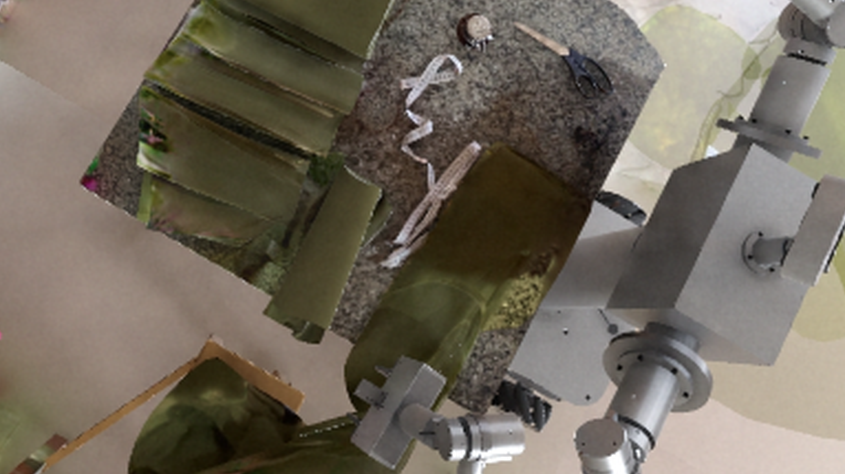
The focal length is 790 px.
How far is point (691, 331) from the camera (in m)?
1.247
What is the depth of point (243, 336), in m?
2.191
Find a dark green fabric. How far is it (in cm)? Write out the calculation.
Pixel: (501, 208)
Opposite edges: (441, 214), (551, 288)
Size in the image = sqrt((551 - 441)**2 + (288 - 214)**2) = 133 px
Physical size ~ 25.8 cm
Depth = focal length * physical size / size in the image = 790 * 25.8 / 133 = 153.2 cm
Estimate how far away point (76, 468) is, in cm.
210.2
